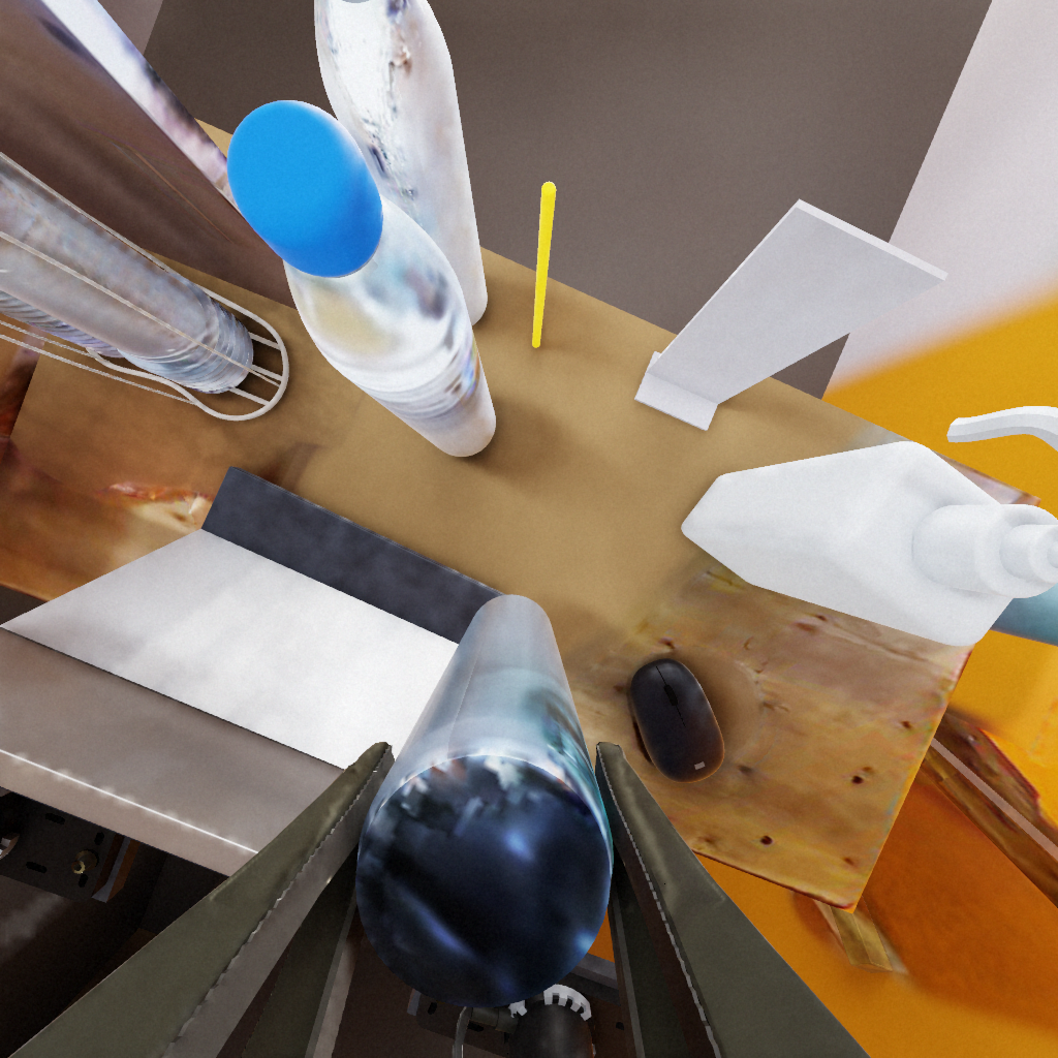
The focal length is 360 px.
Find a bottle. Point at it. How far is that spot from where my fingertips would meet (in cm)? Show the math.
Where the fingertips would meet: at (495, 763), depth: about 8.2 cm
Bottle: at (406, 328), depth: about 10.8 cm
Forward = object depth - fingertip depth = 10.8 - 8.2 = 2.6 cm
Right of the fingertips: about -2.9 cm
Down from the fingertips: about -11.2 cm
Total distance = sqrt(forward^2 + right^2 + down^2) = sqrt(2.6^2 + (-2.9)^2 + (-11.2)^2) = 11.9 cm
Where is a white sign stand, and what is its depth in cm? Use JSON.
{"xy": [779, 299], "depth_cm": 17.2}
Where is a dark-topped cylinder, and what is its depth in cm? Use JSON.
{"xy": [523, 647], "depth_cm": 11.2}
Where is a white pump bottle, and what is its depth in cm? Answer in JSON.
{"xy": [862, 529], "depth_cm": 14.6}
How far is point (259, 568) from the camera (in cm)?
27.0
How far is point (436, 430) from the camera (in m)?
0.195
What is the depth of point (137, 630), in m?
0.207
